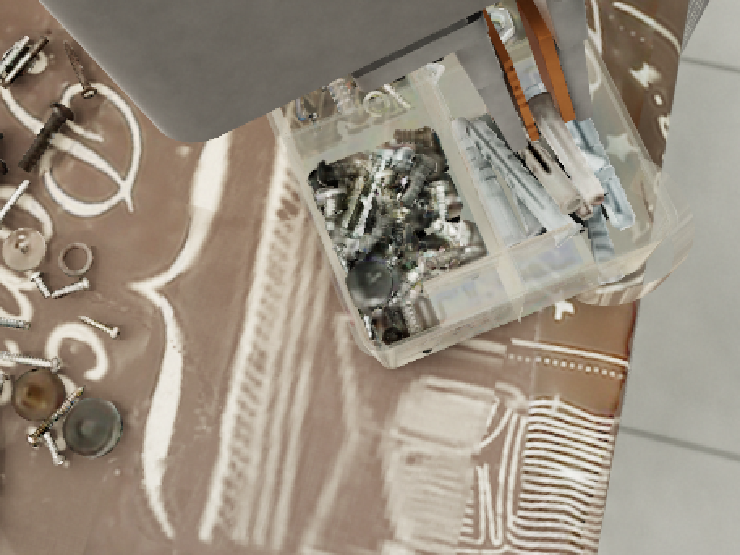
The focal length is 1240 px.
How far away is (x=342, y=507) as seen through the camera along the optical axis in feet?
1.06

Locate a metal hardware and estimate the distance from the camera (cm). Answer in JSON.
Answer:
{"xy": [384, 227], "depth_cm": 32.2}

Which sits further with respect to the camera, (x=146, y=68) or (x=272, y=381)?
(x=272, y=381)

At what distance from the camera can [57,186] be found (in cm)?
35.1

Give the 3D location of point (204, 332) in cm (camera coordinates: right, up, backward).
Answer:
(-4.5, -1.5, -33.8)

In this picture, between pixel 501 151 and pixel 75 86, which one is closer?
pixel 501 151

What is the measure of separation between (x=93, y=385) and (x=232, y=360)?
0.04 meters

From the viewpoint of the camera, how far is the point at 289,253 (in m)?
0.34

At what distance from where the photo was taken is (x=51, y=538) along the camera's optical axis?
329 mm

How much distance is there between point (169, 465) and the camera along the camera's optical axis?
1.085 feet

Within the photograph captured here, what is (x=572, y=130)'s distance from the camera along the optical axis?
12.69 inches

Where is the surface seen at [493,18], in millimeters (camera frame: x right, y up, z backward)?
(35, 73, -346)

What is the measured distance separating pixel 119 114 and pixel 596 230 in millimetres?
139

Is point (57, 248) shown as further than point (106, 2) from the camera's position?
Yes

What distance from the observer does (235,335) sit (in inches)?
13.26

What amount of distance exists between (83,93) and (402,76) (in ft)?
0.49

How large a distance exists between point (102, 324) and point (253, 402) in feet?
0.15

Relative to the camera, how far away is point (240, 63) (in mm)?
204
